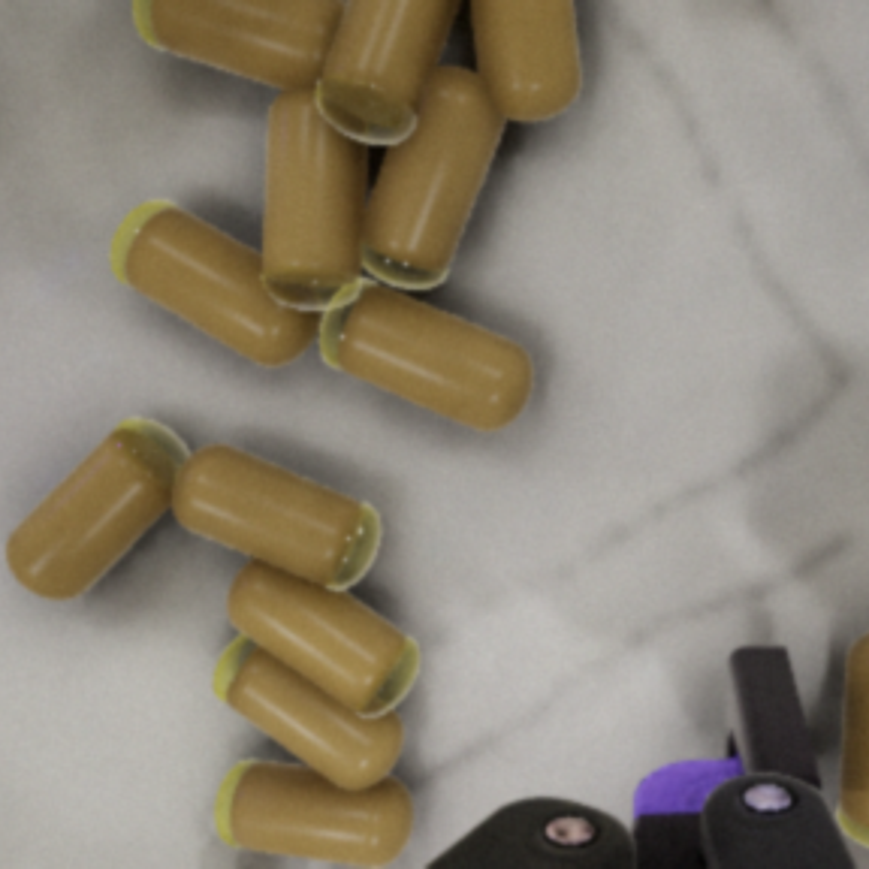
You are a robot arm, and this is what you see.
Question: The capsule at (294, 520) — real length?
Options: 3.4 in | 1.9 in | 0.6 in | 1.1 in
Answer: 1.1 in

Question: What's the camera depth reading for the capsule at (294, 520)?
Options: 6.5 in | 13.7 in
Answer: 6.5 in

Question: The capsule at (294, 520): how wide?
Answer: 0.5 in

